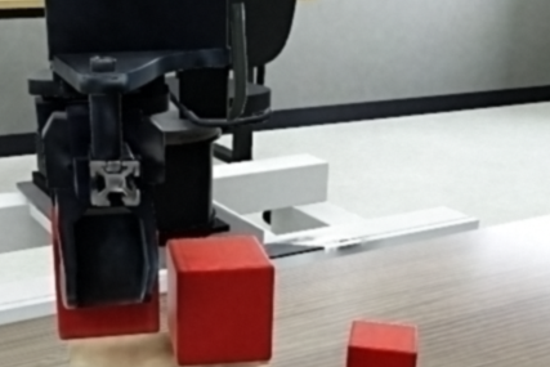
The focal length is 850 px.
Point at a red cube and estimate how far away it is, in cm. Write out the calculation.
Pixel: (219, 307)
Edge pixels: (219, 237), (222, 362)
Span in pixels = √((222 - 219)² + (362 - 237)²) = 125 px
Physical span ≈ 4.0 cm
Distance = focal length · physical span / span in pixels = 850 · 4.0 / 125 = 27.2 cm
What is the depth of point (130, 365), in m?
0.256
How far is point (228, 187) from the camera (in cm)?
78.6
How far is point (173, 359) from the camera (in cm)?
26.0
